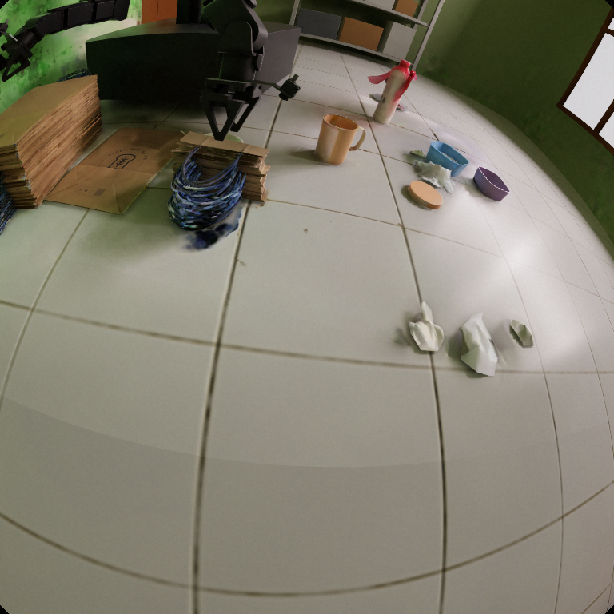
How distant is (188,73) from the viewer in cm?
55.4

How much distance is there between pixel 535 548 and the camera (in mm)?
265

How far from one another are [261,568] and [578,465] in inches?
24.45

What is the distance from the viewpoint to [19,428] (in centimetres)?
22.6

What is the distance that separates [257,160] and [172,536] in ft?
1.775

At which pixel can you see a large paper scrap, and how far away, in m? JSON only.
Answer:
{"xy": [478, 339], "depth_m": 0.421}

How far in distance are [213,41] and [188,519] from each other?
90.1 cm

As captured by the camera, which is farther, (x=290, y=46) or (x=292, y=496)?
(x=290, y=46)

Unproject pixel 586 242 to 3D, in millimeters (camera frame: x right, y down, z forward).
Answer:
(1358, -313, 952)

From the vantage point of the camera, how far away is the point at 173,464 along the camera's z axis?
0.272 metres

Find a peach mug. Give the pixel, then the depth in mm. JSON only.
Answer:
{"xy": [331, 144], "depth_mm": 585}

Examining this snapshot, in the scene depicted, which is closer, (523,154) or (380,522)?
(380,522)

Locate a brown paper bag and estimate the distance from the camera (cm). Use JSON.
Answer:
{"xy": [107, 170], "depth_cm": 47.9}

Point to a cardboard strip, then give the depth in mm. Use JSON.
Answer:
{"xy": [207, 141], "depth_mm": 440}

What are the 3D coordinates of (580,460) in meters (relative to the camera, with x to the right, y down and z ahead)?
(0.572, 0.320, 0.365)

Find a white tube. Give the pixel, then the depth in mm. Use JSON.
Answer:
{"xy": [396, 75], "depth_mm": 717}

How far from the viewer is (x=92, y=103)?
46.6cm

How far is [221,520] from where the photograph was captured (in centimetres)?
25.1

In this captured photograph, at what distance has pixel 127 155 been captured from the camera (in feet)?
1.704

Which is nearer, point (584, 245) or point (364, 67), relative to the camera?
point (584, 245)

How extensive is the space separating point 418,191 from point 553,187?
56.19 inches

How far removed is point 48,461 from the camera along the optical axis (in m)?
0.223
